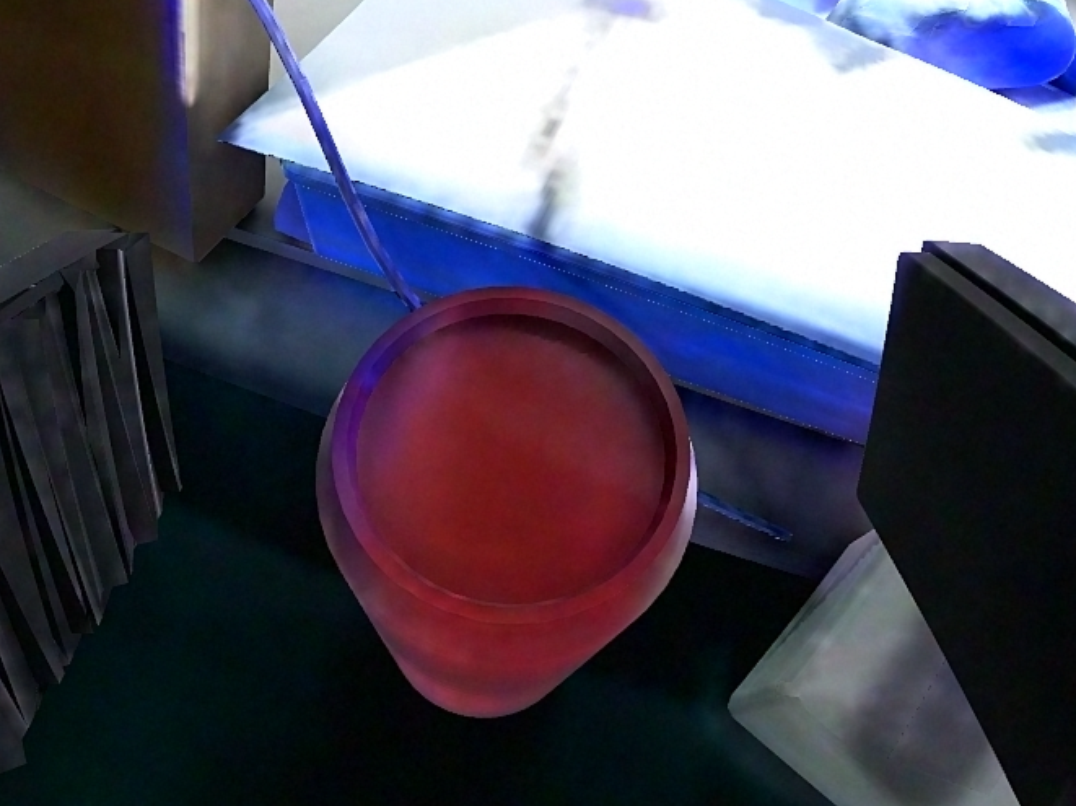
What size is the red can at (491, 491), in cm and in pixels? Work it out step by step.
True span ≈ 5.4 cm
Edge pixels: (358, 602), (654, 356)
Span in the image = √((654 − 358)² + (602 − 356)²) = 385 px
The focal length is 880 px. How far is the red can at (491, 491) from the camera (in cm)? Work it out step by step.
Depth = focal length × true span ÷ span in the image = 880 × 5.4 ÷ 385 = 12.3 cm
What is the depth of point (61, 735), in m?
0.232
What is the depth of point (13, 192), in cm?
31.0
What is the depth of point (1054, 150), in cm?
28.1
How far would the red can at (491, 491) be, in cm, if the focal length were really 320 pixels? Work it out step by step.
Depth = focal length × true span ÷ span in the image = 320 × 5.4 ÷ 385 = 4.5 cm
